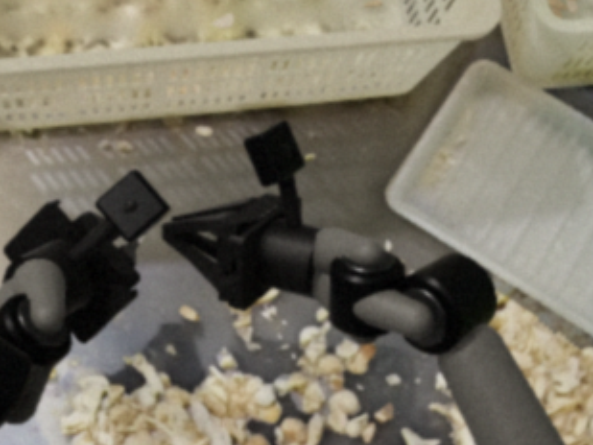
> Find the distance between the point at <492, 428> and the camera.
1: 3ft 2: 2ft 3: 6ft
1
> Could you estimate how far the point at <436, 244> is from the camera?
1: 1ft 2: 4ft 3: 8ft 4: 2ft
2
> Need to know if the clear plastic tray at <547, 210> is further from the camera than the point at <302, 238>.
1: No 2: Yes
2
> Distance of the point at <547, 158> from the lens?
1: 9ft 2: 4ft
2
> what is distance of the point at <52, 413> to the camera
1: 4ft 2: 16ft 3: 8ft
1
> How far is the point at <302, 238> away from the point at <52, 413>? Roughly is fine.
1ft.
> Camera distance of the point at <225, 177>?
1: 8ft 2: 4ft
2
